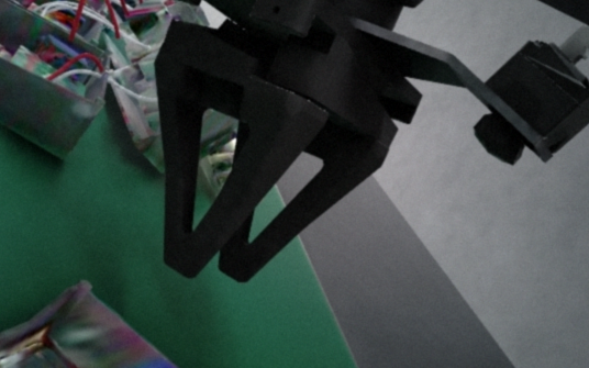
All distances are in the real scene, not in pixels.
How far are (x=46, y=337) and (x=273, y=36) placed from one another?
0.137 meters

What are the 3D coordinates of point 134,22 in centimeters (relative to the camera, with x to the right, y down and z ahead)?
(-11.6, -11.8, 43.6)

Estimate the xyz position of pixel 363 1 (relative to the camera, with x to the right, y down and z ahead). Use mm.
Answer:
(24, -63, 205)

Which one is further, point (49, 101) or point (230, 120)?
point (230, 120)

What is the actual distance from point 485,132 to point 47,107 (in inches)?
8.40

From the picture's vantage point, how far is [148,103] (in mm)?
389

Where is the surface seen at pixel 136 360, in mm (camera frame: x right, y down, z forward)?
(-52, 58, 200)

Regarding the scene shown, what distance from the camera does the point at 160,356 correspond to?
19.8 centimetres

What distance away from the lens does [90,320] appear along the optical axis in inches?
8.02

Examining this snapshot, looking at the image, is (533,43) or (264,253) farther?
(264,253)

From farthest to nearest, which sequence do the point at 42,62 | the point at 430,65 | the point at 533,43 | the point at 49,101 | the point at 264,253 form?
1. the point at 42,62
2. the point at 49,101
3. the point at 264,253
4. the point at 430,65
5. the point at 533,43

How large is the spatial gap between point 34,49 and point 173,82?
0.195 m

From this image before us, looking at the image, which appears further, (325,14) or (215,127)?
(215,127)

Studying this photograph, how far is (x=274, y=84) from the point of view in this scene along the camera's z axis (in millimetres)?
195

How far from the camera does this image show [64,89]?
292mm

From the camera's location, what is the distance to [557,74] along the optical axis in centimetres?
16.8

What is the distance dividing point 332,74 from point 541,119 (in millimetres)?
64

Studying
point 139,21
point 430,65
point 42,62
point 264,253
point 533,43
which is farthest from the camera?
point 139,21

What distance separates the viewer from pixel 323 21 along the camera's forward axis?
0.178 meters

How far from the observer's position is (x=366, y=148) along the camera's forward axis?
22.9cm

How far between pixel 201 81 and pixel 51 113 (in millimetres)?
121

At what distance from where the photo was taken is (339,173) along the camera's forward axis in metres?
0.232
